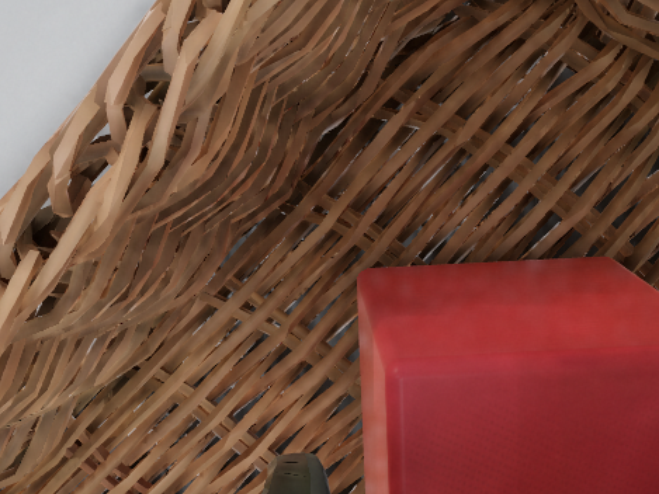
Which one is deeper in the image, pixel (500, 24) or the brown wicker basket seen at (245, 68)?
pixel (500, 24)
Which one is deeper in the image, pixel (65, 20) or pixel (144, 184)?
pixel (65, 20)
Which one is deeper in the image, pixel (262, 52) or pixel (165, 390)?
pixel (165, 390)
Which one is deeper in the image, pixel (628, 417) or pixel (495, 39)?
pixel (495, 39)
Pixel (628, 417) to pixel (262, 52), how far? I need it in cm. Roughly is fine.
~7 cm
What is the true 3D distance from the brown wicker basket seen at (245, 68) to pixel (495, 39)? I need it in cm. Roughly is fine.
~6 cm
